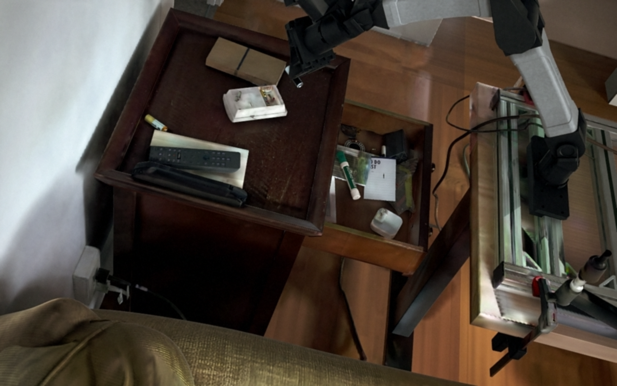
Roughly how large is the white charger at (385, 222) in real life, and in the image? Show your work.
Physical size ≈ 5.8 cm
Opposite edges: (374, 216), (398, 230)
Size in pixels = sqrt((398 - 374)^2 + (230 - 216)^2) = 28 px
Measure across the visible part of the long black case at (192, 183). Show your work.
Physical size ≈ 20.8 cm
Opposite edges: (134, 167), (245, 199)
Size in pixels = sqrt((245 - 134)^2 + (199 - 167)^2) = 116 px
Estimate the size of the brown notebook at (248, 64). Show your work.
Physical size ≈ 16.3 cm
Opposite edges: (211, 50), (280, 77)
Size in pixels = sqrt((280 - 211)^2 + (77 - 50)^2) = 74 px
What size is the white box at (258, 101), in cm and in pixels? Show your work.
Physical size ≈ 12.0 cm
Opposite edges: (225, 106), (282, 99)
Size in pixels = sqrt((282 - 225)^2 + (106 - 99)^2) = 57 px
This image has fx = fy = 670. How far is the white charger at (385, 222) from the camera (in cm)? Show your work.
Depth = focal length * physical size / size in pixels = 670 * 5.8 / 28 = 138.8 cm
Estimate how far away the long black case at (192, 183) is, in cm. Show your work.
Depth = focal length * physical size / size in pixels = 670 * 20.8 / 116 = 120.1 cm
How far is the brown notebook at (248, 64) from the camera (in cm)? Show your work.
Depth = focal length * physical size / size in pixels = 670 * 16.3 / 74 = 147.6 cm
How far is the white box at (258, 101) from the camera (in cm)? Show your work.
Depth = focal length * physical size / size in pixels = 670 * 12.0 / 57 = 141.1 cm
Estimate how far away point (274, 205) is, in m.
1.289
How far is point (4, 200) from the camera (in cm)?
90.6
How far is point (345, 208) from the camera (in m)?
1.461
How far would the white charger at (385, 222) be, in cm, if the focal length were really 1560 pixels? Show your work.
Depth = focal length * physical size / size in pixels = 1560 * 5.8 / 28 = 323.1 cm
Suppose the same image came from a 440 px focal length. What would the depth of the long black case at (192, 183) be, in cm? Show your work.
Depth = focal length * physical size / size in pixels = 440 * 20.8 / 116 = 78.9 cm
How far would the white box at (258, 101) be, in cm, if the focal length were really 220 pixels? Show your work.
Depth = focal length * physical size / size in pixels = 220 * 12.0 / 57 = 46.3 cm
